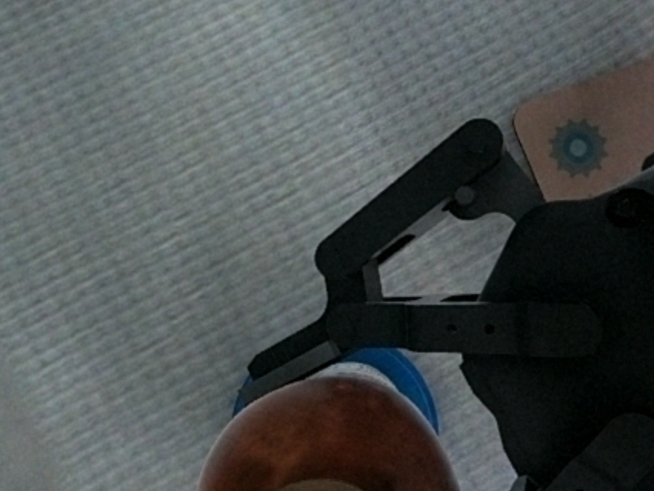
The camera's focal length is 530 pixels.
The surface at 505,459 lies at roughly 261 mm from the camera.
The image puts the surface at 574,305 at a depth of 113 mm.
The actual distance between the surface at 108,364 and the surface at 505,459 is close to 215 mm.
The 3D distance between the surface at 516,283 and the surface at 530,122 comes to 197 mm.
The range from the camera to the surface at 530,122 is 294 mm.
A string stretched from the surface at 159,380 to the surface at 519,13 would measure 290 mm.
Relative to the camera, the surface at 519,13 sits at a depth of 312 mm.
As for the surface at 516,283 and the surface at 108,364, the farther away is the surface at 108,364.
